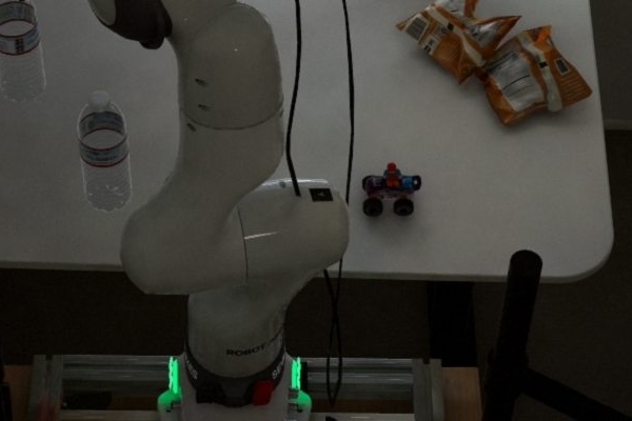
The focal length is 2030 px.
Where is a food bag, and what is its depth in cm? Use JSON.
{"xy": [462, 38], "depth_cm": 285.3}
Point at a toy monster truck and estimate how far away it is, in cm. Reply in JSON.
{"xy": [377, 184], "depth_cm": 267.9}
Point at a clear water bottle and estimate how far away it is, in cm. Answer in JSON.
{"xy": [24, 40], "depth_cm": 266.1}
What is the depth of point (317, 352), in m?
3.448
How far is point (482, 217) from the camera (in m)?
2.709
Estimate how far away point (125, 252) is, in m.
2.187
